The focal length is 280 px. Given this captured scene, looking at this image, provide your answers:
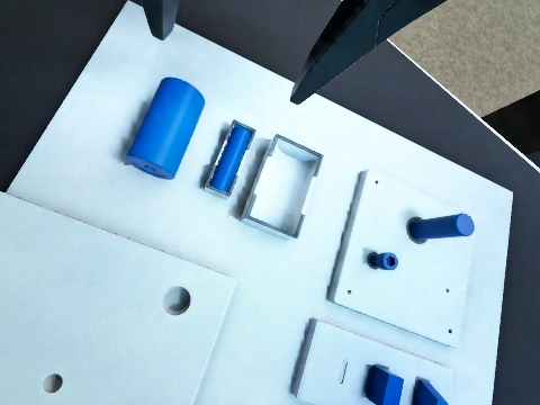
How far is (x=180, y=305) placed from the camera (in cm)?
17.8

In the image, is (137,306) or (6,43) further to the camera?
(6,43)

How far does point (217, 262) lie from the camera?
0.623 feet

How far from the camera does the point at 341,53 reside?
86 millimetres

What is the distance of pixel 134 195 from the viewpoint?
0.596 feet

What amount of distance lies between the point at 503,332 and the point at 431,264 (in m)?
0.10

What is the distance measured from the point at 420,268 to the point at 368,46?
19.6 cm

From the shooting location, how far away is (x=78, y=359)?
14.5cm

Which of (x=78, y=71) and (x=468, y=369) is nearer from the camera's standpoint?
(x=78, y=71)

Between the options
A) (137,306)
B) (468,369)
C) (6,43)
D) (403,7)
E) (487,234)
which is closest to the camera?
(403,7)

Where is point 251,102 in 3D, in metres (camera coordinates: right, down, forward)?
(-0.016, -0.080, 0.221)

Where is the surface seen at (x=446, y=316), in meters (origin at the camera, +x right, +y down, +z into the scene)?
(0.136, 0.089, 0.226)

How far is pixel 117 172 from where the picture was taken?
181 mm

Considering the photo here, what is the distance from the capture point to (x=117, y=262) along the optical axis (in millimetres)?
159

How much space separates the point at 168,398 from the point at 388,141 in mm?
253

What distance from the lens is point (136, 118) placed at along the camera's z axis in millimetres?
192

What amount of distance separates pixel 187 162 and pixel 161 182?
23 millimetres
